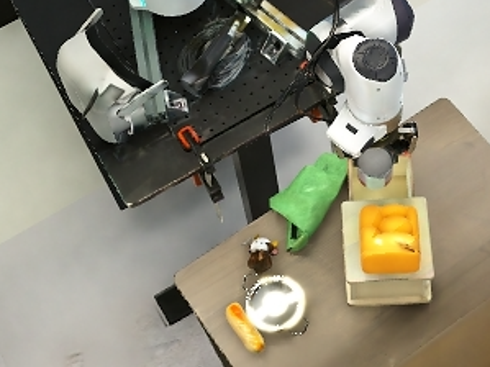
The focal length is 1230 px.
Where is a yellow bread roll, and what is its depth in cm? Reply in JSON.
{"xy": [240, 325], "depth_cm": 214.4}
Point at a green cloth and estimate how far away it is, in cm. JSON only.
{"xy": [317, 187], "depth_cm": 227.9}
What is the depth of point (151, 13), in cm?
242.1
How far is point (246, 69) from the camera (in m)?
2.35
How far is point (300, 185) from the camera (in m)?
2.28
